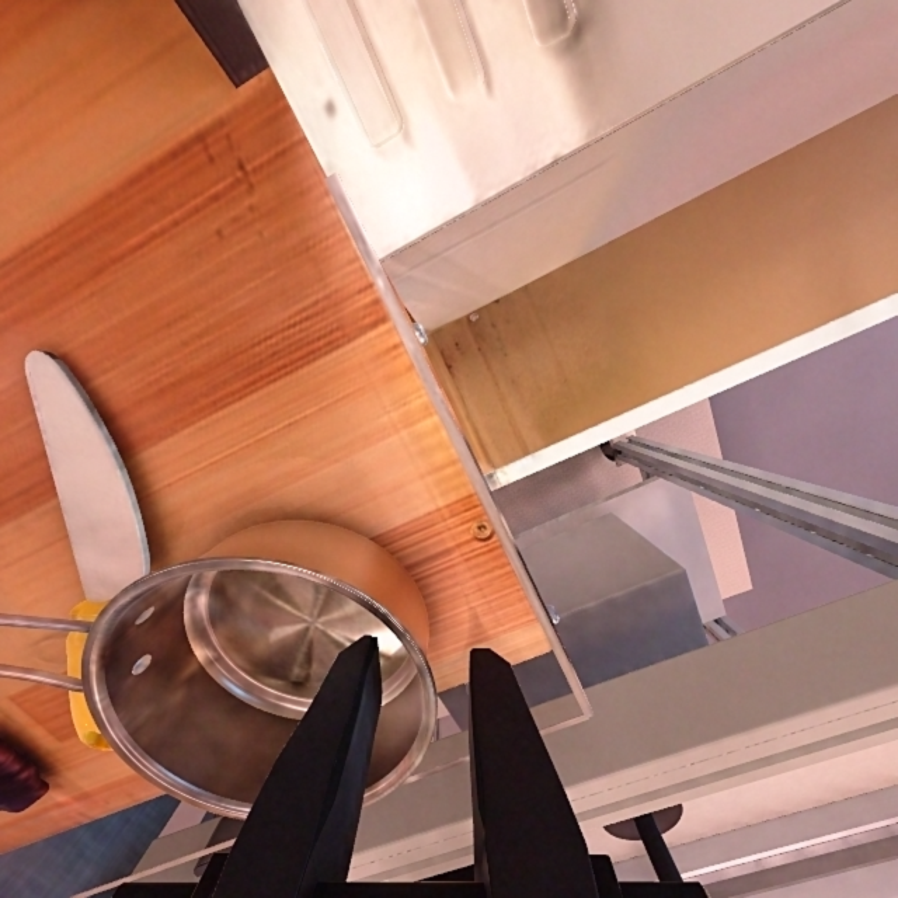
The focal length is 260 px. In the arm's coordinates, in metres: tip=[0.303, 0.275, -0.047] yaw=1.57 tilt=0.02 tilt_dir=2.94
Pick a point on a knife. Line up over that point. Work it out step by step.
Knife: pixel (69, 413)
Spot straight below the gripper: (430, 617)
Offset right in the image ~ -0.106 m
Offset up in the image ~ 0.079 m
Image right, in the arm's axes = (cos(yaw), sin(yaw)) = (cos(1.57), sin(1.57)) = (0.001, 1.000)
Image up, in the arm's axes = (-sin(yaw), cos(yaw)) = (-1.000, 0.001)
Move = offset right * image right + offset up * image up = -0.106 * (0.001, 1.000) + 0.079 * (-1.000, 0.001) = (-0.079, -0.106) m
Target = tip + move = (0.303, 0.275) + (-0.079, -0.106) = (0.224, 0.169) m
Distance to move = sqrt((-0.079)**2 + (-0.106)**2) = 0.132 m
Lined up before the move (within 0.02 m)? 0.132 >= 0.02, so no
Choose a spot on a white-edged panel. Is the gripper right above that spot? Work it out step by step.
White-edged panel: pixel (785, 351)
Spot straight below the gripper: (430, 617)
Offset right in the image ~ 0.202 m
Offset up in the image ~ 0.107 m
Image right, in the arm's axes = (cos(yaw), sin(yaw)) = (cos(1.57), sin(1.57)) = (0.001, 1.000)
Image up, in the arm's axes = (-sin(yaw), cos(yaw)) = (-1.000, 0.001)
Move = offset right * image right + offset up * image up = 0.202 * (0.001, 1.000) + 0.107 * (-1.000, 0.001) = (-0.107, 0.202) m
Target = tip + move = (0.303, 0.275) + (-0.107, 0.202) = (0.196, 0.477) m
Distance to move = sqrt((-0.107)**2 + 0.202**2) = 0.229 m
Lined up (within 0.02 m)? 0.229 >= 0.02, so no
